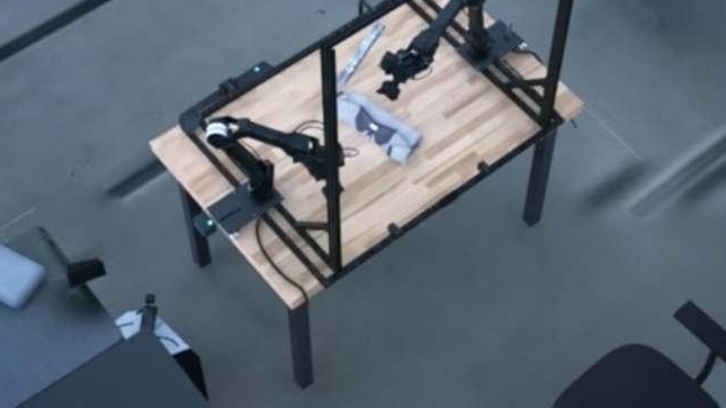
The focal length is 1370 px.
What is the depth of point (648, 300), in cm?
498.8
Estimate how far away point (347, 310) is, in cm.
494.7
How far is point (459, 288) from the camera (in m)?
5.01
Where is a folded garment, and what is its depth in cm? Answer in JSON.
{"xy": [390, 128], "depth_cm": 444.2}
